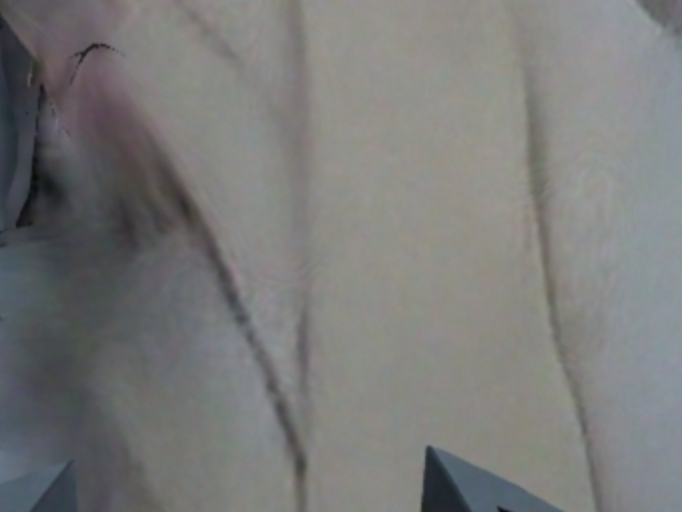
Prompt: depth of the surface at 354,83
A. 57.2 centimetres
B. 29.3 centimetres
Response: B. 29.3 centimetres

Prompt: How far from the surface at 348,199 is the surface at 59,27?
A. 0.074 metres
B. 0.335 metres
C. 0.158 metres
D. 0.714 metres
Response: A. 0.074 metres

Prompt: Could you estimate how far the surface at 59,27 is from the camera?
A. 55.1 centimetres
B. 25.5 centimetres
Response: B. 25.5 centimetres

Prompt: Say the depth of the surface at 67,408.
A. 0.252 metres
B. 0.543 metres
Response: A. 0.252 metres

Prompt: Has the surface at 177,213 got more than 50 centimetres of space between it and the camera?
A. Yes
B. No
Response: B. No

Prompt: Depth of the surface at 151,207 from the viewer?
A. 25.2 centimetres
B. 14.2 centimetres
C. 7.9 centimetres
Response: A. 25.2 centimetres

